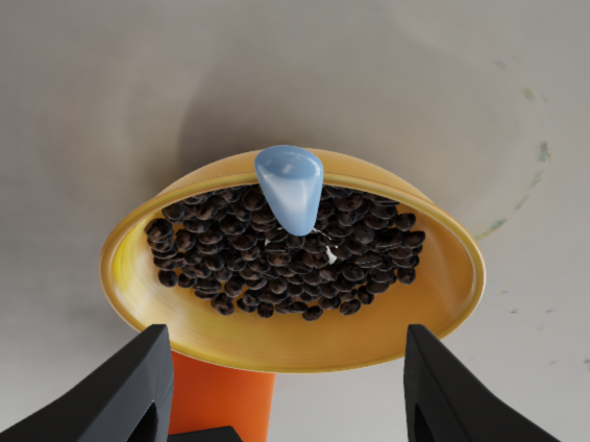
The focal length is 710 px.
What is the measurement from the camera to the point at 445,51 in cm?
24.7

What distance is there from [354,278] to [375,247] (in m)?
0.022

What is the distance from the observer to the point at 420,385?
0.115 m

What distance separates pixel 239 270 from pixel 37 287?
136mm

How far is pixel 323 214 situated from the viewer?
0.901 feet

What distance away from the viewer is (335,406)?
20.19 inches

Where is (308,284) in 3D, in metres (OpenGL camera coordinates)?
(0.006, -0.028, -0.320)

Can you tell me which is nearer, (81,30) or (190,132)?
(81,30)

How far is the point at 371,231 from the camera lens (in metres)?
0.285

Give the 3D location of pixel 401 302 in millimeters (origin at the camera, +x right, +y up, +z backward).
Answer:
(49, -38, -325)

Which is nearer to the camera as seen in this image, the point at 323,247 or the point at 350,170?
the point at 350,170

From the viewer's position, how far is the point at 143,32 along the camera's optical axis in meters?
0.244

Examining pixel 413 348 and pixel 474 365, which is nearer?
pixel 413 348

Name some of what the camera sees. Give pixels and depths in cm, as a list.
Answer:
- spoon (284, 193): 20.8 cm

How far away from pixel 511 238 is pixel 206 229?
148 millimetres

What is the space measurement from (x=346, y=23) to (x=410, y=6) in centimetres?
2.2

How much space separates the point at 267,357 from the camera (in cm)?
34.4

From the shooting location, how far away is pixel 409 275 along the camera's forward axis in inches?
12.15
